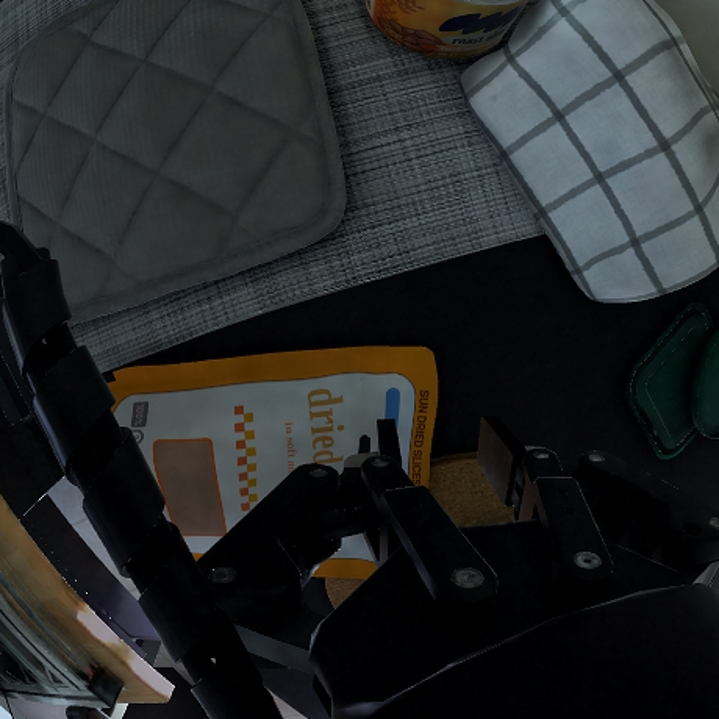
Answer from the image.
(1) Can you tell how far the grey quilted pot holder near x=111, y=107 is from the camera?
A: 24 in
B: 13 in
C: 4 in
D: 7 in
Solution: D
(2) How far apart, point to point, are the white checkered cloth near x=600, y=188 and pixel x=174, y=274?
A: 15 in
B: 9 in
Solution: B
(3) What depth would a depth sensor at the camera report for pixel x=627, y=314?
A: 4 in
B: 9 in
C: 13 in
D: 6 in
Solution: B
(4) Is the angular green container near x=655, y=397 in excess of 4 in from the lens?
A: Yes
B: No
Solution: A
